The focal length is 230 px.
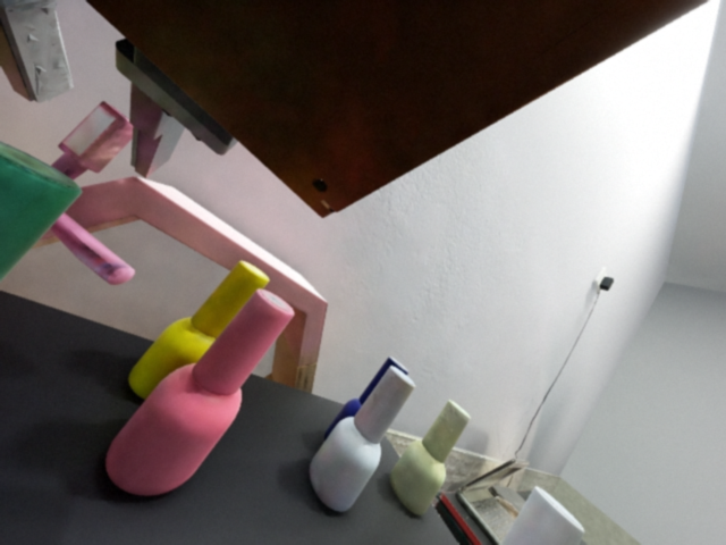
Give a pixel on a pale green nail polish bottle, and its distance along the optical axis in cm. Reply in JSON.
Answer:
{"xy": [424, 476], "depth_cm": 15.9}

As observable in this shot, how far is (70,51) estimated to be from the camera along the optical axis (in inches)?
6.55

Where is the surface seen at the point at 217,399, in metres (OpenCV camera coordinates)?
(-0.054, 0.047, 0.085)

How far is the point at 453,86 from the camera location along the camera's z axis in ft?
0.127

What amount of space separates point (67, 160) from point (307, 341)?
168 mm

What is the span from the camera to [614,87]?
0.616 metres

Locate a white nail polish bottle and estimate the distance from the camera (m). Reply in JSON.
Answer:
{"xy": [331, 480], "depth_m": 0.119}

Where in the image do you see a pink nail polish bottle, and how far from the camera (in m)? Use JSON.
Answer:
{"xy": [141, 464], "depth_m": 0.074}

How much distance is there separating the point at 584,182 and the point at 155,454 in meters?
0.996

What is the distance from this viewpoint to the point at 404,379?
0.131 m

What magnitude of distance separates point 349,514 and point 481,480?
773 mm

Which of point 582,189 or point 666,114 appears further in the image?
point 666,114

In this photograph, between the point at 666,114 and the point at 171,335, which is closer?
the point at 171,335

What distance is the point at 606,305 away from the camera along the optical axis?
119.6 centimetres

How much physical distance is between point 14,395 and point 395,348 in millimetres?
409

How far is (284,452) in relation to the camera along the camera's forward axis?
13.2 centimetres

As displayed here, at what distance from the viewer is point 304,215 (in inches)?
11.09

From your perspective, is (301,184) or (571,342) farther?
(571,342)

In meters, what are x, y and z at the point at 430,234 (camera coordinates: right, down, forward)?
(0.120, -0.067, 0.402)

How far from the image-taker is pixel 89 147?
9.7cm
